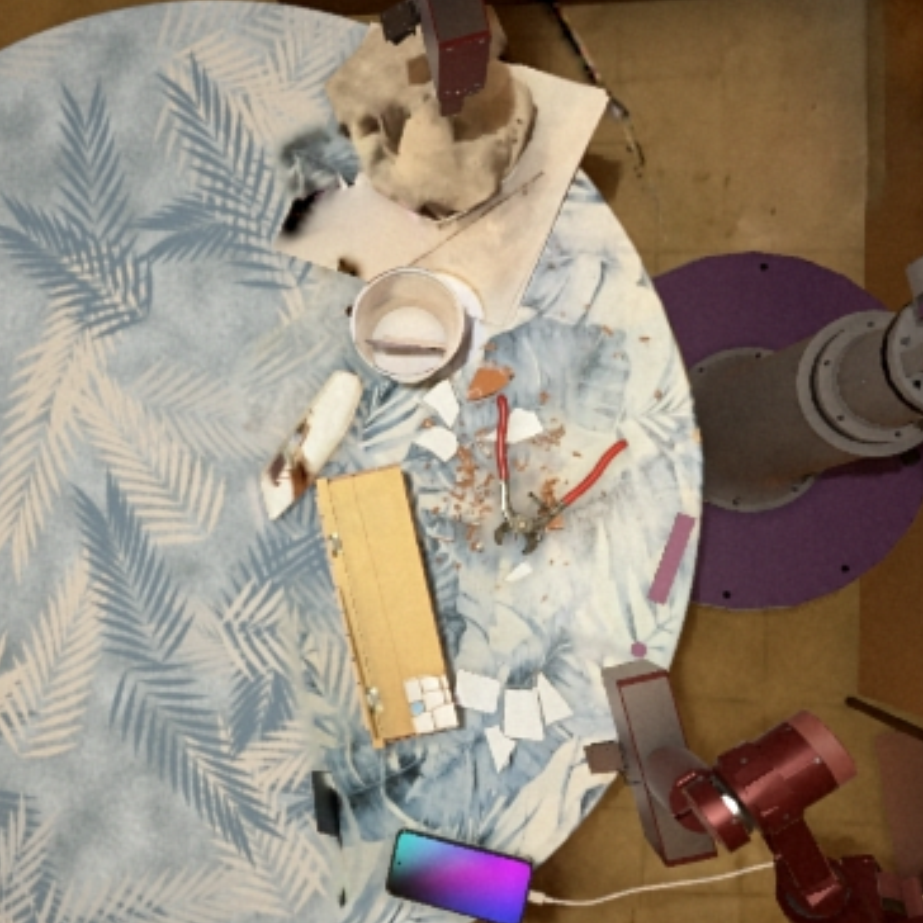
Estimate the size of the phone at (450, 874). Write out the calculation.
Actual size ≈ 15.3 cm
Opposite edges: (390, 859), (527, 895)
Size in the image = sqrt((527 - 390)^2 + (895 - 859)^2) = 142 px
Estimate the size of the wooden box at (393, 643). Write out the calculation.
Actual size ≈ 27.8 cm
Opposite edges: (355, 472), (414, 737)
Size in the image = sqrt((414 - 355)^2 + (737 - 472)^2) = 271 px
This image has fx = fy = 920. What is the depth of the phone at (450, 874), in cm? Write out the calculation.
Distance = focal length * actual size / size in the image = 920 * 15.3 / 142 = 99.1 cm
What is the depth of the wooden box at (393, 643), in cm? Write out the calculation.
Distance = focal length * actual size / size in the image = 920 * 27.8 / 271 = 94.4 cm
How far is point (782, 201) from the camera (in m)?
1.719
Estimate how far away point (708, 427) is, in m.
1.319
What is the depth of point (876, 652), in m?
1.607
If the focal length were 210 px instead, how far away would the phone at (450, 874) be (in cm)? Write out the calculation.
Distance = focal length * actual size / size in the image = 210 * 15.3 / 142 = 22.6 cm
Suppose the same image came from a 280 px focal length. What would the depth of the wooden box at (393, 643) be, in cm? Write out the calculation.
Distance = focal length * actual size / size in the image = 280 * 27.8 / 271 = 28.7 cm
